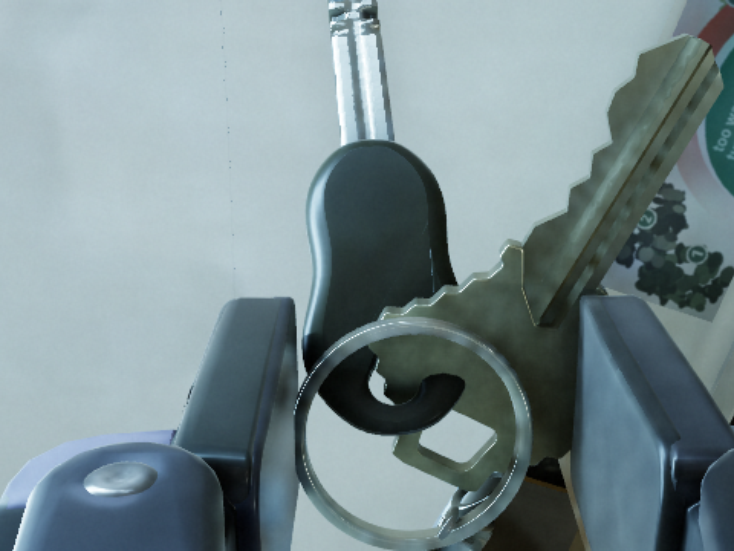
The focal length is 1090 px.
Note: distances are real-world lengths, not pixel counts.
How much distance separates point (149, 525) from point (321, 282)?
56 mm

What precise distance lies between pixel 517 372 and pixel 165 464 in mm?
51

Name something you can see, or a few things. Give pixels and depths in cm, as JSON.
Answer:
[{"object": "keys", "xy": [372, 302], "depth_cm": 11.6}]

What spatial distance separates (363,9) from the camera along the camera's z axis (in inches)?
5.50

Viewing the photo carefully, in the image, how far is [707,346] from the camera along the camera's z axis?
38.4 cm

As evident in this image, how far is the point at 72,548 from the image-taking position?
2.39 inches

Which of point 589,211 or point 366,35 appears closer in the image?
point 589,211

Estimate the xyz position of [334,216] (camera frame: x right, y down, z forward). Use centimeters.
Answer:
(-0.4, -0.7, 12.1)

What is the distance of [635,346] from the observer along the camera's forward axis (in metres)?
0.096

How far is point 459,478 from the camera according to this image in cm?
11.7

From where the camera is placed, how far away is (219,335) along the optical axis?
0.100 m

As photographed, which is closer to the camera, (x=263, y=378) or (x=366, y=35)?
(x=263, y=378)

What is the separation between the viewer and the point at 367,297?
0.382 ft

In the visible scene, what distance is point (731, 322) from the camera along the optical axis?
381 millimetres

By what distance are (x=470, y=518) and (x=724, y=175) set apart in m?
0.279

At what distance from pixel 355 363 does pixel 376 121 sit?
0.032m

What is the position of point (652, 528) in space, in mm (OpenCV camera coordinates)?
(21, 18, 79)

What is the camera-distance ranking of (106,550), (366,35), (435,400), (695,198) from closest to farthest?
(106,550), (435,400), (366,35), (695,198)
